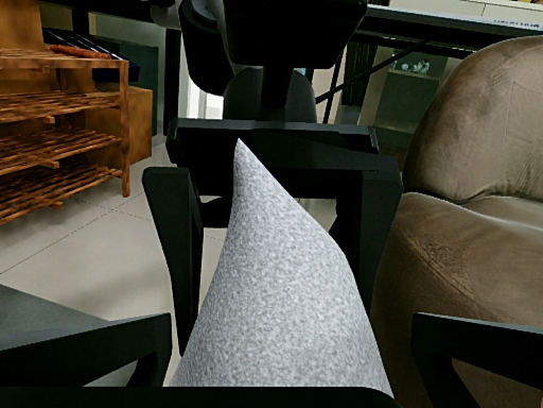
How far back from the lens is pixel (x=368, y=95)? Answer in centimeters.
Roughly 171.8 centimeters
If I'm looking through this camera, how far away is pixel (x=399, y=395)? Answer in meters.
Roughly 0.592 meters
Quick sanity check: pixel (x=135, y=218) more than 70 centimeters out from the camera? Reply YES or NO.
YES
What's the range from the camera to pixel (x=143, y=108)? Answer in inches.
Roughly 64.0 inches
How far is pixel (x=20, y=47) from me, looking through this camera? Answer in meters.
Roughly 1.112 meters
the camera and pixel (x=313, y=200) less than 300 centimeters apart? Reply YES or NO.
YES
